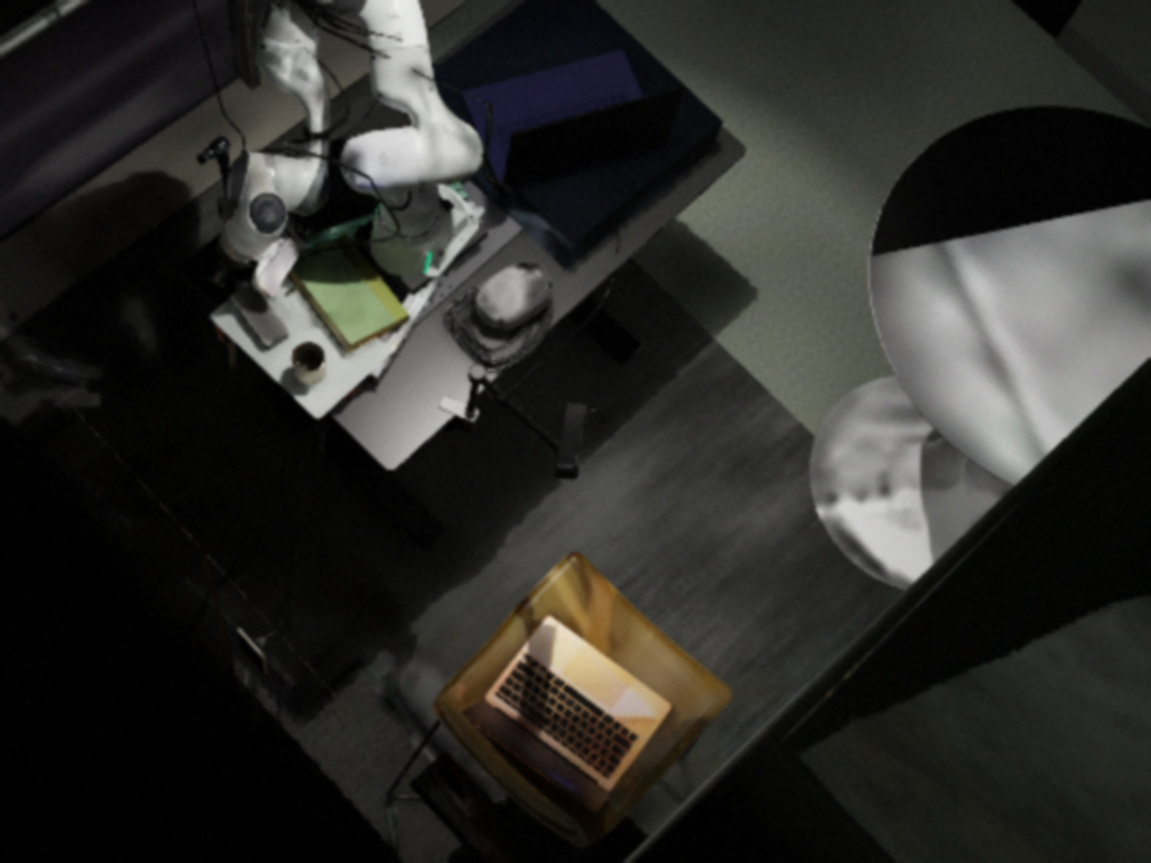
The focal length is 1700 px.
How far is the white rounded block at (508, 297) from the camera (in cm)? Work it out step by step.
True size ≈ 15.7 cm
Edge pixels: (478, 313), (550, 277)
Size in the image = √((550 − 478)² + (313 − 277)²) = 80 px
Distance = focal length × true size ÷ size in the image = 1700 × 15.7 ÷ 80 = 333.6 cm
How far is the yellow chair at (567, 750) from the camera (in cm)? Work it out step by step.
True size ≈ 42.6 cm
Edge pixels: (467, 660), (632, 808)
Size in the image = √((632 − 467)² + (808 − 660)²) = 222 px
Distance = focal length × true size ÷ size in the image = 1700 × 42.6 ÷ 222 = 326.2 cm
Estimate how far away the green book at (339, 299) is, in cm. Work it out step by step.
True size ≈ 14.6 cm
Edge pixels: (318, 316), (376, 271)
Size in the image = √((376 − 318)² + (316 − 271)²) = 73 px
Distance = focal length × true size ÷ size in the image = 1700 × 14.6 ÷ 73 = 340.0 cm
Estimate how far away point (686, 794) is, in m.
4.030
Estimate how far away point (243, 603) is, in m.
4.069
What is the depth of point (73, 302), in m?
4.307
